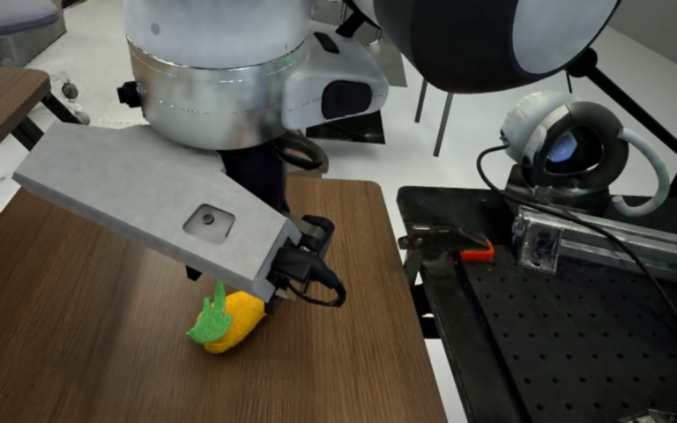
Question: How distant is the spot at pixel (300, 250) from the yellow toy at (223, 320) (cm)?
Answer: About 21.0 centimetres, straight-line.

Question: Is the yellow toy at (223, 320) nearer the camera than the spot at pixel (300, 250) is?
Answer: no

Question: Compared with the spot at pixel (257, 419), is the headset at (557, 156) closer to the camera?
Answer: no

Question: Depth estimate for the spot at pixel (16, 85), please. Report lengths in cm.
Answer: Looks like 56.0 centimetres.

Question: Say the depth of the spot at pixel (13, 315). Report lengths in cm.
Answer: 46.3 centimetres or so.

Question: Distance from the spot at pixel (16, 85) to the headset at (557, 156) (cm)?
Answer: Around 61.5 centimetres, point to point.

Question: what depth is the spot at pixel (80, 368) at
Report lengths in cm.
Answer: 42.6 centimetres, roughly.

